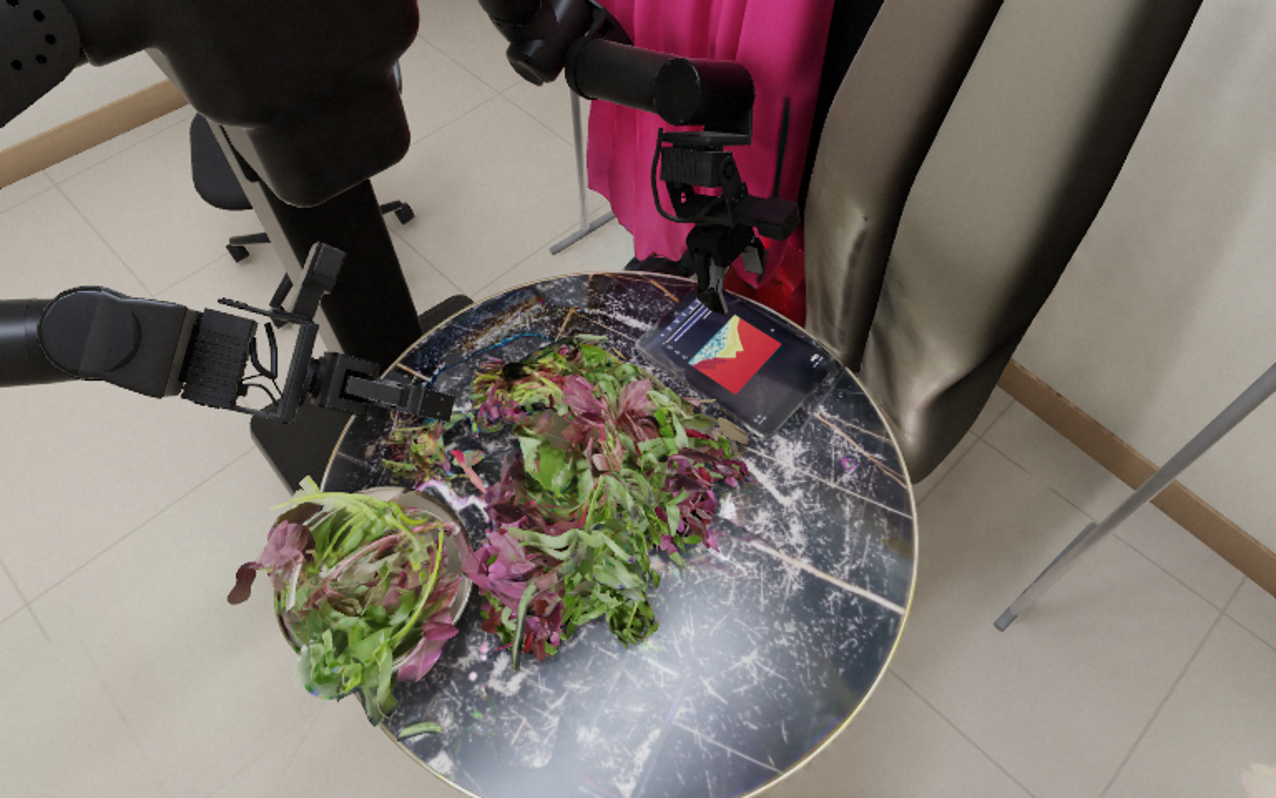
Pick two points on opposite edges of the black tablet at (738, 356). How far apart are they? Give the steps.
True size ≈ 24.5 cm
Endpoints: (669, 309), (803, 402)
Size in pixels = sqrt((803 - 669)^2 + (402 - 309)^2) = 163 px
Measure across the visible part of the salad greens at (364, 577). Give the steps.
True size ≈ 23.2 cm
Endpoints: (292, 679), (414, 507)
Size in pixels = sqrt((414 - 292)^2 + (679 - 507)^2) = 211 px
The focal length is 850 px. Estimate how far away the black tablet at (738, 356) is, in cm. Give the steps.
Depth = focal length * true size / size in pixels = 850 * 24.5 / 163 = 127.8 cm
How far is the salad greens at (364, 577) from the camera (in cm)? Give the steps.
Depth = focal length * true size / size in pixels = 850 * 23.2 / 211 = 93.5 cm
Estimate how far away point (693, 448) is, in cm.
109.1
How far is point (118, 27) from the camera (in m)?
0.726
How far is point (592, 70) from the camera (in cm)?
111.9
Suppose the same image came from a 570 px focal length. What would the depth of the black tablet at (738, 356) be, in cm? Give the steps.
Depth = focal length * true size / size in pixels = 570 * 24.5 / 163 = 85.7 cm
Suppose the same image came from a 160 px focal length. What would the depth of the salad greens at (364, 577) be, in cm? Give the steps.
Depth = focal length * true size / size in pixels = 160 * 23.2 / 211 = 17.6 cm
